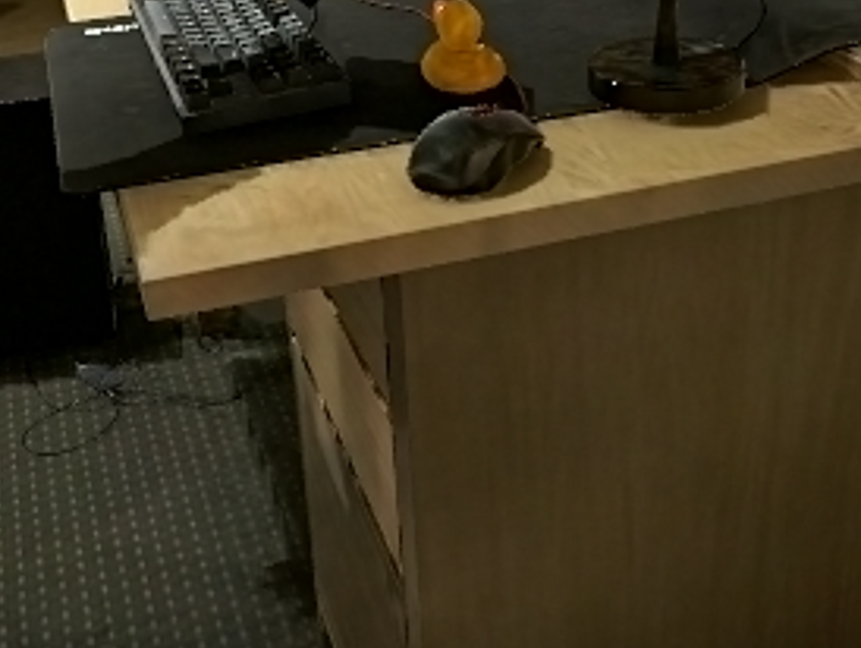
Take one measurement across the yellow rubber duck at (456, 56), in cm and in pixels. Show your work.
Physical size ≈ 7.4 cm
Endpoints: (433, 11), (475, 91)
Size in the image = √((475 - 433)² + (91 - 11)²) = 90 px
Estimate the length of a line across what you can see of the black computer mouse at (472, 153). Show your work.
Physical size ≈ 6.2 cm
Endpoints: (438, 116), (499, 182)
Size in the image = √((499 - 438)² + (182 - 116)²) = 90 px
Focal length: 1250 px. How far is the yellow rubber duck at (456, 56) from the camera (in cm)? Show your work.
Depth = focal length · physical size / size in the image = 1250 · 7.4 / 90 = 102.8 cm
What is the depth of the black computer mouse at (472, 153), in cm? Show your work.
Depth = focal length · physical size / size in the image = 1250 · 6.2 / 90 = 86.1 cm
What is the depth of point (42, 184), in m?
1.965
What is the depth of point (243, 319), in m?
2.131
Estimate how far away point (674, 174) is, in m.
0.840
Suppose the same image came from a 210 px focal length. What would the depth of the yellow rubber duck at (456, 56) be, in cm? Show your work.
Depth = focal length · physical size / size in the image = 210 · 7.4 / 90 = 17.3 cm
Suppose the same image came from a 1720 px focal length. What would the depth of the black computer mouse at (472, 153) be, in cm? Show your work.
Depth = focal length · physical size / size in the image = 1720 · 6.2 / 90 = 118.5 cm
